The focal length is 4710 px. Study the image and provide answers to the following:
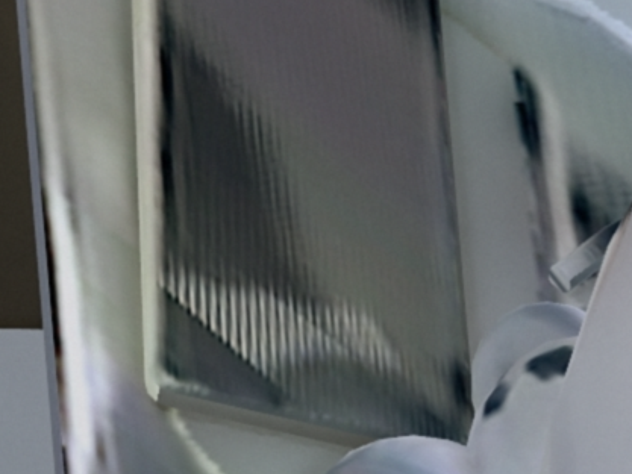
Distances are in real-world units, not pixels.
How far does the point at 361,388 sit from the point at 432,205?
6.5cm

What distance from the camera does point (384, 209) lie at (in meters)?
1.220

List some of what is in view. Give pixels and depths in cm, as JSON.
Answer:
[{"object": "smartphone", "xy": [335, 196], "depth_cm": 122.0}]

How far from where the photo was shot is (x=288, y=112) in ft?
4.052

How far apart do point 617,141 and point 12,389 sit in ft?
1.392

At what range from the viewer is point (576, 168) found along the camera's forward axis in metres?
1.256

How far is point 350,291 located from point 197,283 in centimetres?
3.9

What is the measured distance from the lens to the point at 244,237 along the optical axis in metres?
1.206

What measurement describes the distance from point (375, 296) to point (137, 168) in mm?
76

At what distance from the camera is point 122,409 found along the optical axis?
1.181 m

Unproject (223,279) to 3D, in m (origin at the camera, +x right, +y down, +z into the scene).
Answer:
(-0.023, 0.011, 1.197)

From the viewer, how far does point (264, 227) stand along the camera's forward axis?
120.9 centimetres

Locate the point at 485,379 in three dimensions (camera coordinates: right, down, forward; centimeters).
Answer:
(4.2, 3.6, 117.7)

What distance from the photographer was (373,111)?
48.82 inches

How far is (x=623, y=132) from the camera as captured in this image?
1.266 m
